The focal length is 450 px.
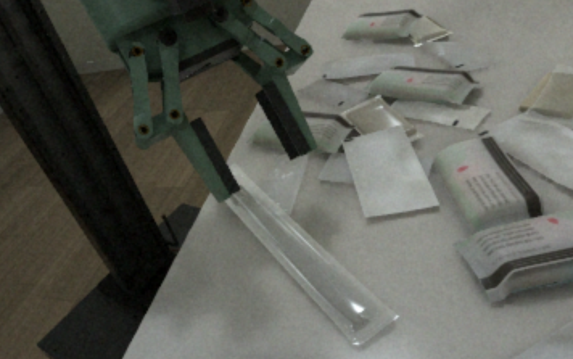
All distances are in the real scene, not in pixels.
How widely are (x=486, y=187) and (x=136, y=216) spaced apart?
0.87 m

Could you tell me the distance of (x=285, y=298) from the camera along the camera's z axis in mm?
273

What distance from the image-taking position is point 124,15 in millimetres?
249

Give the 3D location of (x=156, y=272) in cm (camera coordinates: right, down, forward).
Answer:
(-32.1, 23.0, 108.5)

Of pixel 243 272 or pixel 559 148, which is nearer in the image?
pixel 243 272

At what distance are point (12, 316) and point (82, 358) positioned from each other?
88.7 cm

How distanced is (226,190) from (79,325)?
941mm

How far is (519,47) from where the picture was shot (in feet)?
1.52

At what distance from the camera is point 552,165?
313 mm

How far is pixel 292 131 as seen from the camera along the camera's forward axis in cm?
28.2

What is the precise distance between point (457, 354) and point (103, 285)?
1.03 meters

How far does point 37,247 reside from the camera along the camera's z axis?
1.91m

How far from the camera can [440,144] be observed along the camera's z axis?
365 millimetres

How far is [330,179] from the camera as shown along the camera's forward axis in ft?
1.16

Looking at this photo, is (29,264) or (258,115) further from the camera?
(29,264)

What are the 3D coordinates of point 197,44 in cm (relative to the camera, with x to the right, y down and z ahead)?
(-5.4, -8.0, 26.8)

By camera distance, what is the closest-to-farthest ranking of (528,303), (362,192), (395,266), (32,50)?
(528,303)
(395,266)
(362,192)
(32,50)
